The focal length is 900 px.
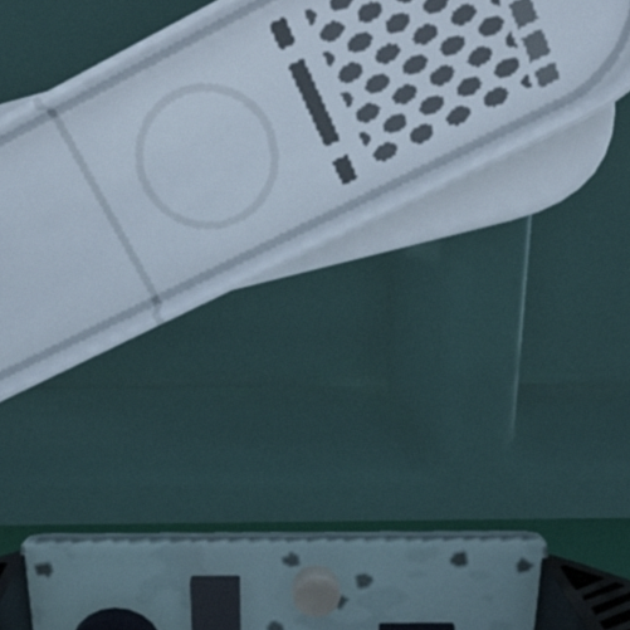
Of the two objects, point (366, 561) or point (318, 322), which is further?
point (318, 322)

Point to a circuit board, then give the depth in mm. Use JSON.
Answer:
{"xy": [318, 629], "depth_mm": 115}

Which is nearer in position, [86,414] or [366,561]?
[366,561]

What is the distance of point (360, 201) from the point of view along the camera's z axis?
0.136 meters

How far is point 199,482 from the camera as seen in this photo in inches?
6.23

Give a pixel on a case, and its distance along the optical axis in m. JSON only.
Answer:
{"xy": [253, 146], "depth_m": 0.134}

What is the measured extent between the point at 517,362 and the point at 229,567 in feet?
0.229

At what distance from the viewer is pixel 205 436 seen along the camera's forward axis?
0.166 metres

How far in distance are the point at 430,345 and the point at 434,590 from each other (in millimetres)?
53

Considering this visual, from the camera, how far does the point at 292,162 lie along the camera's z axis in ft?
0.442

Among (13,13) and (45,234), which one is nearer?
(45,234)

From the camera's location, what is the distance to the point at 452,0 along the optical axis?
0.426 ft

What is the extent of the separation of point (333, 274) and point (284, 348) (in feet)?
0.057

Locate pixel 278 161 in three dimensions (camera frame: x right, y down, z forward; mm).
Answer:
(-5, -23, 135)

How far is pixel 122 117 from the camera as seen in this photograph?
132 millimetres

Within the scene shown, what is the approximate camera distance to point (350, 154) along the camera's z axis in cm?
13.5

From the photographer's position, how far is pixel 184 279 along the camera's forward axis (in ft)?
0.456

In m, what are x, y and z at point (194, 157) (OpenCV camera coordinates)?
(-0.018, -0.023, 0.134)

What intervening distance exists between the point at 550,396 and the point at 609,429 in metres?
0.014
